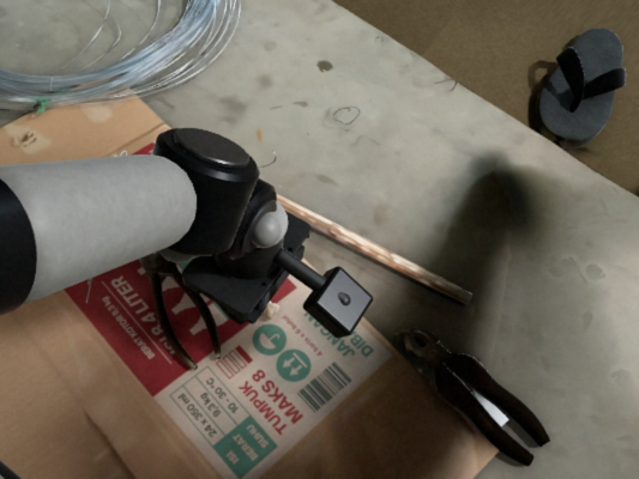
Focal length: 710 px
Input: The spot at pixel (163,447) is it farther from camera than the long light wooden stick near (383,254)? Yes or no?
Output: no
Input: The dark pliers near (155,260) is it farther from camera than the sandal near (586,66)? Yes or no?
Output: no
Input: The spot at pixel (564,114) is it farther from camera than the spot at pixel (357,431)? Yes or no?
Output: yes
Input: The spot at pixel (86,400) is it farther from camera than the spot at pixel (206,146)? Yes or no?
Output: yes
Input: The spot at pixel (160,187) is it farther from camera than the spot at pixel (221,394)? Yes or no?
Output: no
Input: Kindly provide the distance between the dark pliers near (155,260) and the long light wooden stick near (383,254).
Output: 225 mm
